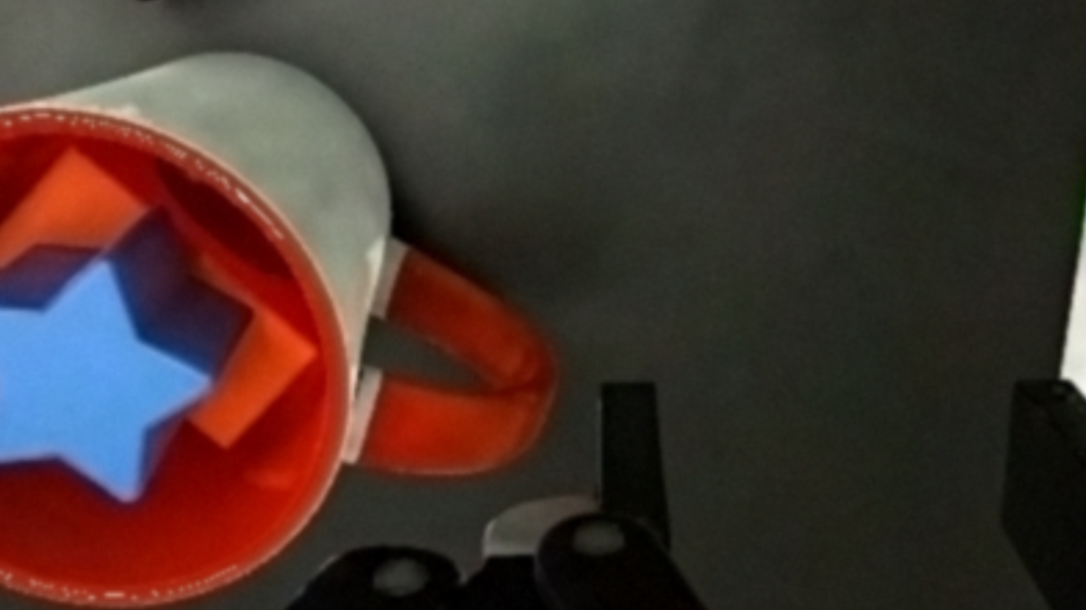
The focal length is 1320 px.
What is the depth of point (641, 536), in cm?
12.4
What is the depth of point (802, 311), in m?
0.34
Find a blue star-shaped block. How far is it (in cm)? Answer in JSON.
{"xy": [87, 336], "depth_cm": 21.7}
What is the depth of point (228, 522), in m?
0.25
